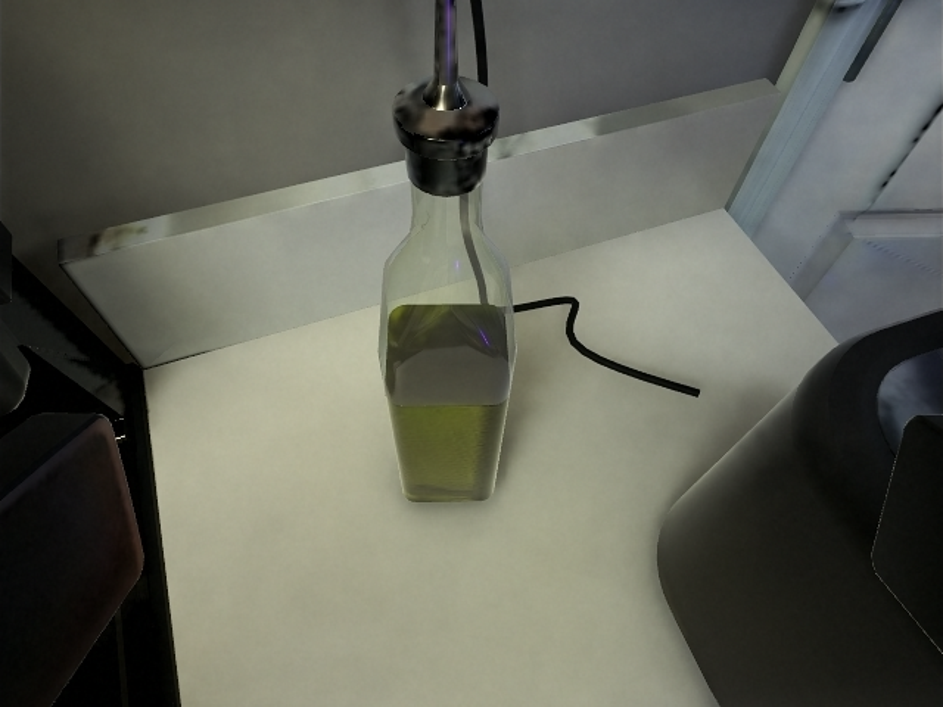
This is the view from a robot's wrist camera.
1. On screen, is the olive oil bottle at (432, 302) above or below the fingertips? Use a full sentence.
In the picture, the olive oil bottle at (432, 302) is above the fingertips.
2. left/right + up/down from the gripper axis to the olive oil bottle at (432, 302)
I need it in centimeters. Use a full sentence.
The in-plane displacement from the gripper axis to the olive oil bottle at (432, 302) amounts to 1.9 cm to the left and 2.3 cm down.
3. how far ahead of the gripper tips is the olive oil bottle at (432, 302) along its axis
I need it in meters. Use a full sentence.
The forward offset of the olive oil bottle at (432, 302) from the gripper's fingertips along the tool axis is 0.144 m.
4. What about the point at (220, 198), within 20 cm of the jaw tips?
no
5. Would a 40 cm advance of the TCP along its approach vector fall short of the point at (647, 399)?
no
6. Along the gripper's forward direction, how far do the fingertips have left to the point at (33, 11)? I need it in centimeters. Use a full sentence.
In the gripper's forward direction, the gap from the tips to the point at (33, 11) measures 23.3 cm.
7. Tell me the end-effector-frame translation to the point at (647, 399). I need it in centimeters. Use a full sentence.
The TCP reaches the point at (647, 399) after a tool-frame translation of 11.8 cm to the right, 14.2 cm down and 31.3 cm forward.
